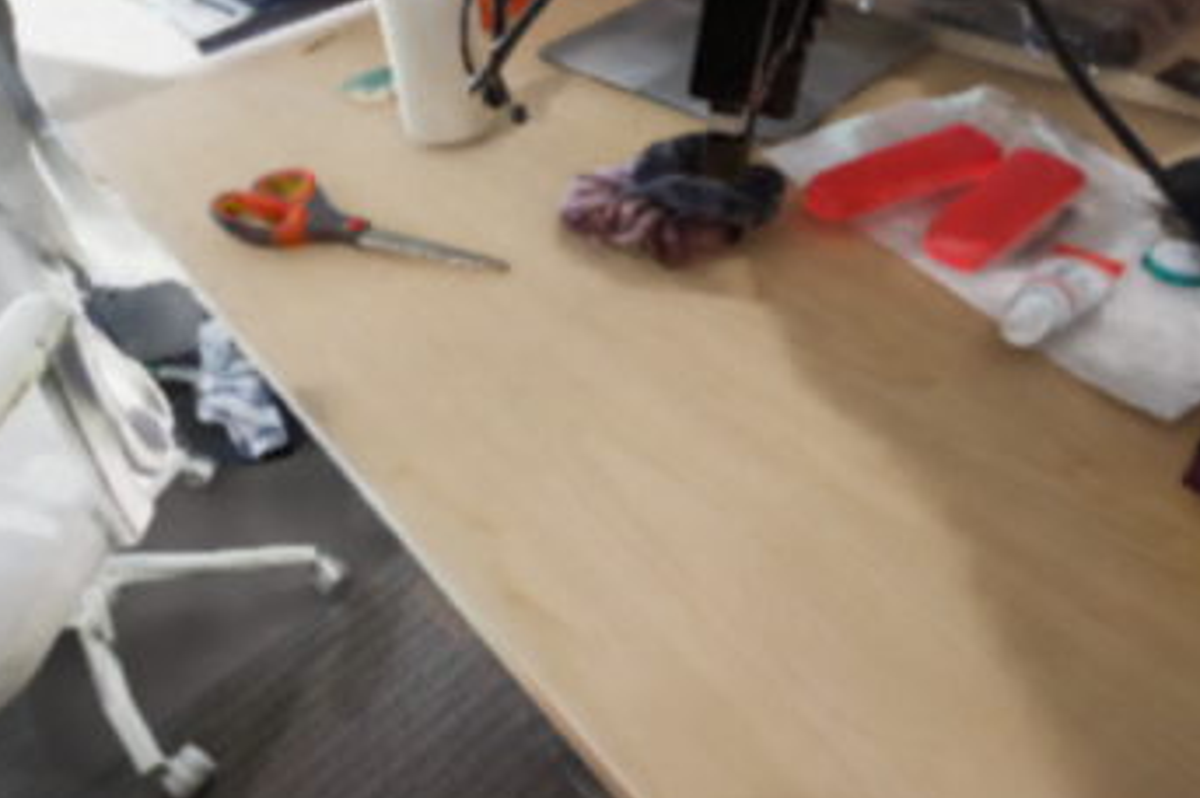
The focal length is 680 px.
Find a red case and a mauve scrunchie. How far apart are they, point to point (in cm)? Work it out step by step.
Red case: at (900, 180), depth ≈ 39.4 cm
Mauve scrunchie: at (593, 218), depth ≈ 40.4 cm
Difference across the image ≈ 17.7 cm
Depth difference = 40.4 - 39.4 = 1.0 cm
Distance = √(difference across the image² + depth difference²) = √(17.7² + 1.0²) = 17.7 cm
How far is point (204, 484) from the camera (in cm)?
127.3
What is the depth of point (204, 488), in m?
1.280
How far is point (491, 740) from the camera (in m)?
0.951
